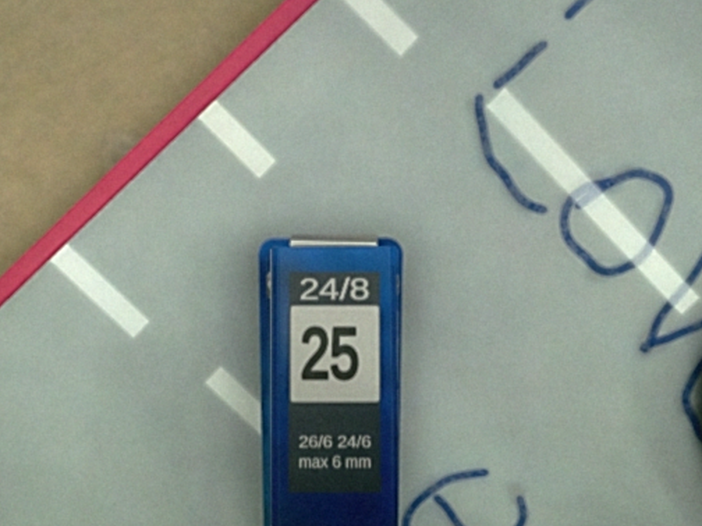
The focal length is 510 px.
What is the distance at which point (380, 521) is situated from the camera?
3.55 inches

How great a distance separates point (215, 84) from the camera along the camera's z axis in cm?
12.7

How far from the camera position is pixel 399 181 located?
0.433 ft

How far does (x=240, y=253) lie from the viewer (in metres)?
0.13

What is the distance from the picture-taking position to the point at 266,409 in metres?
0.12

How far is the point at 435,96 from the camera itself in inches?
5.18

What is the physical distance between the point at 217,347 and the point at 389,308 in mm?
57

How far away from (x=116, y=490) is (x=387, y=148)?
116 millimetres

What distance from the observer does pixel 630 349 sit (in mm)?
138

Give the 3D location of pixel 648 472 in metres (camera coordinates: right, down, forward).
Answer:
(0.079, 0.058, 0.140)

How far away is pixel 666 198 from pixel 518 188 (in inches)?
1.48

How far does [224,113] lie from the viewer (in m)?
0.13

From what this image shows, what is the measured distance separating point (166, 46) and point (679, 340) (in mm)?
153

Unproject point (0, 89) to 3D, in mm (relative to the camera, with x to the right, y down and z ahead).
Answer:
(-91, -44, 129)

